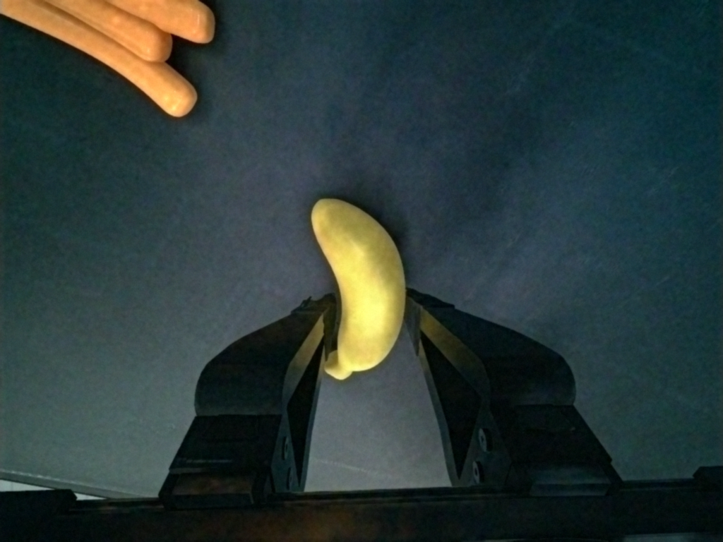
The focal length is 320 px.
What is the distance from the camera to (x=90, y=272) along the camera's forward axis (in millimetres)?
152

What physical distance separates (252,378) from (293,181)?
0.284ft

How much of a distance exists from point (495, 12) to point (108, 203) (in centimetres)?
16.5

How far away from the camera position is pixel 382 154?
0.128 m

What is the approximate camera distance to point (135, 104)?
0.382 ft

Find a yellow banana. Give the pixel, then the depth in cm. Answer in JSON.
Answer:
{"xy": [383, 276], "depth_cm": 12.2}

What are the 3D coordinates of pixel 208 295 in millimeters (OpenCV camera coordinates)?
(-77, 12, 160)

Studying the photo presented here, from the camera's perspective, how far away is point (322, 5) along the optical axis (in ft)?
0.340

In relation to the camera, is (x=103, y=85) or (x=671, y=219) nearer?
(x=103, y=85)

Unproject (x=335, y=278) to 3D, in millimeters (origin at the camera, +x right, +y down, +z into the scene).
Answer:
(-13, 4, 157)

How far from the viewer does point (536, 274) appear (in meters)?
0.159

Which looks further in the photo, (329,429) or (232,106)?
(329,429)

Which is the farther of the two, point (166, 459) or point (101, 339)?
point (166, 459)

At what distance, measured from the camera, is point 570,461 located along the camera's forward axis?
6.1cm

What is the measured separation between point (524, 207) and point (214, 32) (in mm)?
137

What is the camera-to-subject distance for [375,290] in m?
0.123

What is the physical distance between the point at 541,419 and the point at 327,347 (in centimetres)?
8.1

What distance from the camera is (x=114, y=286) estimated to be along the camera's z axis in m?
0.156
